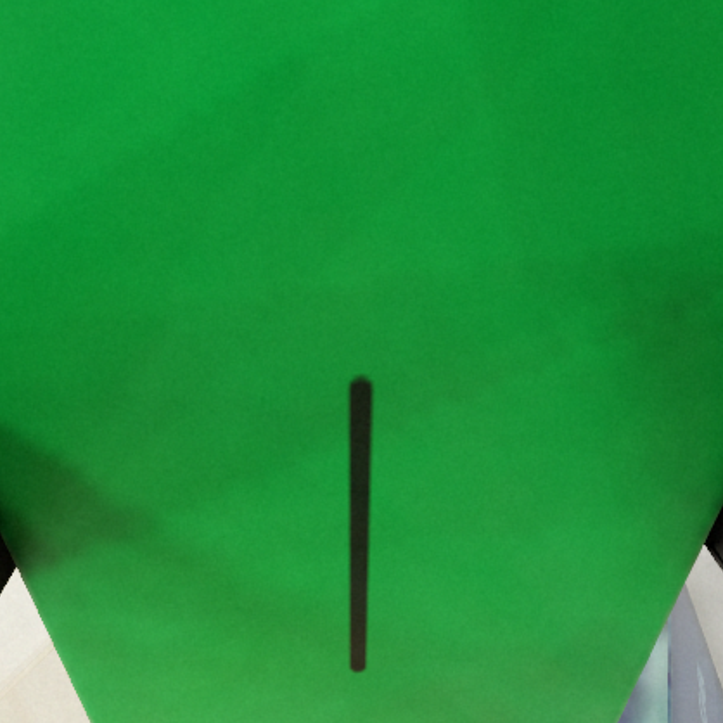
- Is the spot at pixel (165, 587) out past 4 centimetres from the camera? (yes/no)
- yes
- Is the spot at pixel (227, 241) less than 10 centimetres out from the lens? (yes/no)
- yes
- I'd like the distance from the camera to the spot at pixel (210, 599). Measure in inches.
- Maybe 2.9 inches.
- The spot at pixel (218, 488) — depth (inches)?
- Roughly 2.5 inches.
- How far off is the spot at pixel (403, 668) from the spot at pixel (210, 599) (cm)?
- About 2.3 centimetres, straight-line.
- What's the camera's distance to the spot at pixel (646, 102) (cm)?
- About 4.2 centimetres.
